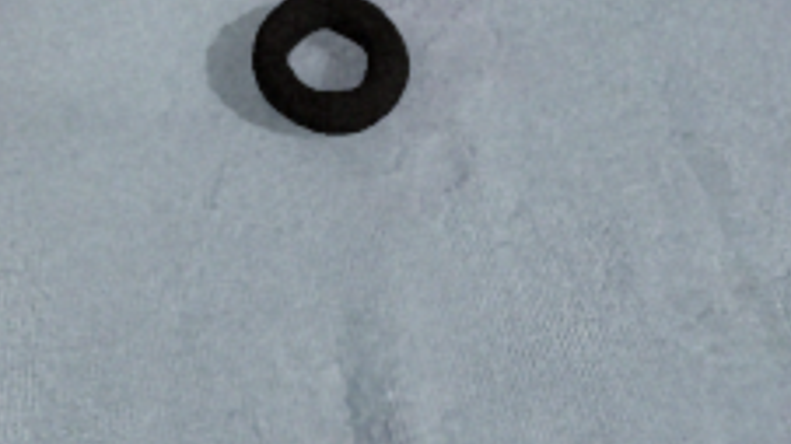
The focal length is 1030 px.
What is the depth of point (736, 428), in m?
0.247
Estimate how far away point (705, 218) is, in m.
0.280
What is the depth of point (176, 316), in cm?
27.2
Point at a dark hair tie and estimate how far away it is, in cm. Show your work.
Pixel: (313, 106)
Endpoints: (276, 6), (384, 115)
Size in the image = sqrt((384 - 276)^2 + (115 - 6)^2) = 153 px
Physical size ≈ 4.6 cm
Depth = focal length * physical size / size in the image = 1030 * 4.6 / 153 = 31.0 cm
